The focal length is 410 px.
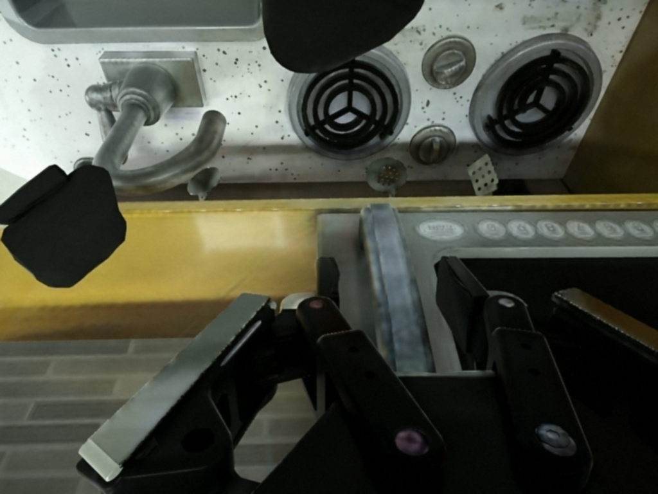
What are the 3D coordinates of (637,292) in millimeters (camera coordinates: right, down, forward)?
(156, 23, 208)

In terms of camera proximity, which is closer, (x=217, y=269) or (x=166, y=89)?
(x=217, y=269)

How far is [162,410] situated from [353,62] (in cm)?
39.2

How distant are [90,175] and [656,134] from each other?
476 millimetres

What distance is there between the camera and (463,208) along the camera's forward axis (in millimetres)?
242

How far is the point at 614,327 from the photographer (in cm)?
10.6

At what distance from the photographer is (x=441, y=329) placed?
7.14 inches

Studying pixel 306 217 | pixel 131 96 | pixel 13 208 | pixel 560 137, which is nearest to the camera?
pixel 13 208

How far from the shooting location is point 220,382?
9.5 centimetres

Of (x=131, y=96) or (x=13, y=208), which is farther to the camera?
(x=131, y=96)

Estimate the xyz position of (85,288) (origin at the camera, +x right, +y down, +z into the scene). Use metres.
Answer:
(-0.168, 0.029, 0.284)

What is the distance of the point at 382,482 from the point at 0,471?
0.307 m

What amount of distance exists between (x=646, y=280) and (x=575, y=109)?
0.309 metres

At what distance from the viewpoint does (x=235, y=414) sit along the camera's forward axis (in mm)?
104

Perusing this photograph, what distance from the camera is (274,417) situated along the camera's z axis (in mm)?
287

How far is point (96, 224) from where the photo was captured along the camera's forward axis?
0.064 m

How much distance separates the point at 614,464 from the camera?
0.243 ft
